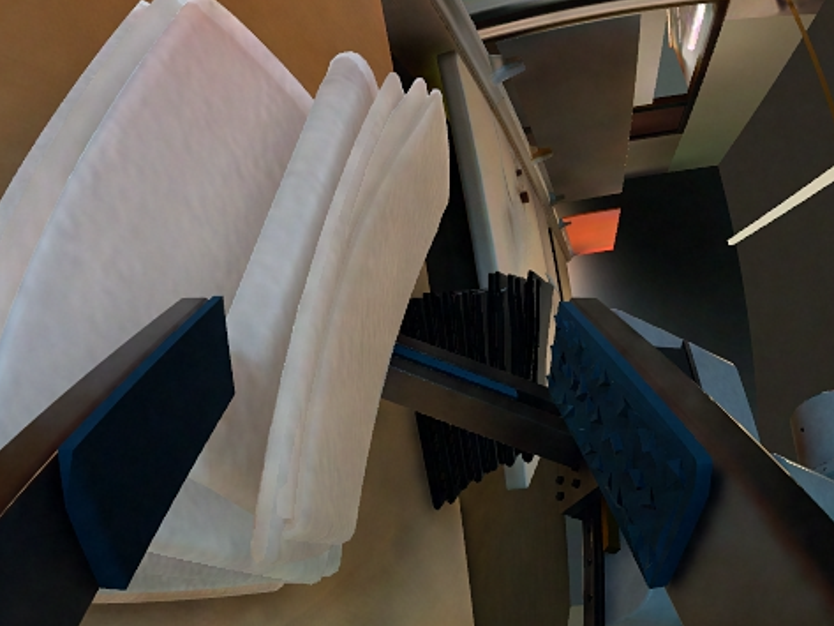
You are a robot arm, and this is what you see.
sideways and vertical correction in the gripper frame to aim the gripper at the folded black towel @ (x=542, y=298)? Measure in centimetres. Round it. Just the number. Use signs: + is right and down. +12, +9
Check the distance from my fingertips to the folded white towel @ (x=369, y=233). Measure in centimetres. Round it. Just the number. 6
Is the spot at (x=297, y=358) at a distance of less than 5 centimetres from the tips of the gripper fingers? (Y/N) Y
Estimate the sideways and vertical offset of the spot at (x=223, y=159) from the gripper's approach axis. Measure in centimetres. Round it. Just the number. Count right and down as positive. -5, -3
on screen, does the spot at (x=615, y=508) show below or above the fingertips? below
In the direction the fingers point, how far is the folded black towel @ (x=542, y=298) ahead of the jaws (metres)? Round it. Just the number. 0.32
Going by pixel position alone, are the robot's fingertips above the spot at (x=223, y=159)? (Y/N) N
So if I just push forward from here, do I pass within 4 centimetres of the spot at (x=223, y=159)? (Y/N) N
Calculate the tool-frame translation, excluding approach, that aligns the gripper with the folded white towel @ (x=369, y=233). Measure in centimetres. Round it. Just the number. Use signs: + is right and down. -1, -1
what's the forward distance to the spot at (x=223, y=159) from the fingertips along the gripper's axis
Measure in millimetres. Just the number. 52
